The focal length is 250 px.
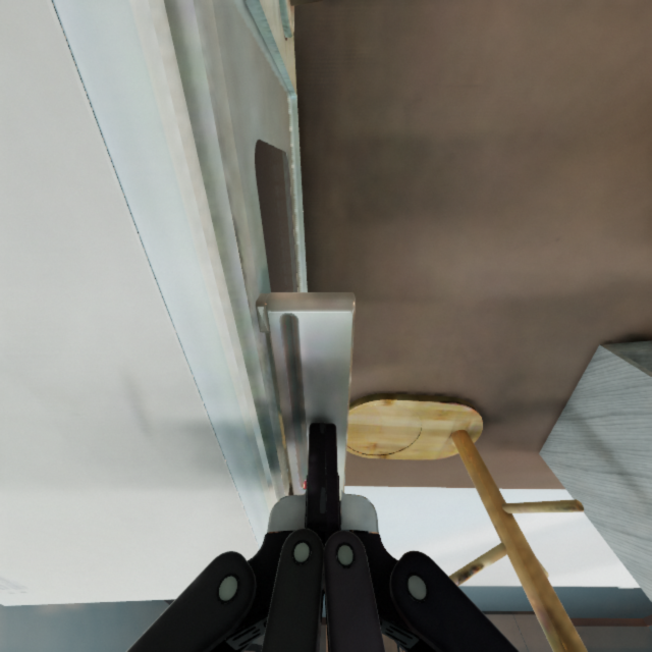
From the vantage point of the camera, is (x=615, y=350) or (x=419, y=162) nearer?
(x=419, y=162)

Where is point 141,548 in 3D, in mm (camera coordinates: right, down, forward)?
(-94, 113, 127)

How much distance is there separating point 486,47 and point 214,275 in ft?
0.86

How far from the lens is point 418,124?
0.20m

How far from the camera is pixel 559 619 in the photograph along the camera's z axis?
0.701 ft

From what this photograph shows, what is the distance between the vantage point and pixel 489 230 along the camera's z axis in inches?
9.48

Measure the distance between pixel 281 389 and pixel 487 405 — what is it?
0.38m

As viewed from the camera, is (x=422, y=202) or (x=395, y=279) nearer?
(x=422, y=202)

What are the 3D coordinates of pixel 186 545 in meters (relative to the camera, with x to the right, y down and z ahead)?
(-0.070, 0.111, 0.127)

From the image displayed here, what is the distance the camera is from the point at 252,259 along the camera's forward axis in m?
0.08

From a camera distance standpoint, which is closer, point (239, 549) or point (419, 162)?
point (239, 549)

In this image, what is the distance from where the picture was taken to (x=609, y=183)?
0.22 metres

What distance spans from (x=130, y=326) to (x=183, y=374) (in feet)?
0.06

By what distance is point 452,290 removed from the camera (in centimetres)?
27.3

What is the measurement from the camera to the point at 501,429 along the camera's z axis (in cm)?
39.5

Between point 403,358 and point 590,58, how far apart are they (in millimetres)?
287

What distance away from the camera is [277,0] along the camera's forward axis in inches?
4.10

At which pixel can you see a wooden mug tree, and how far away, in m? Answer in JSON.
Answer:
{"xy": [420, 418], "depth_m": 0.360}
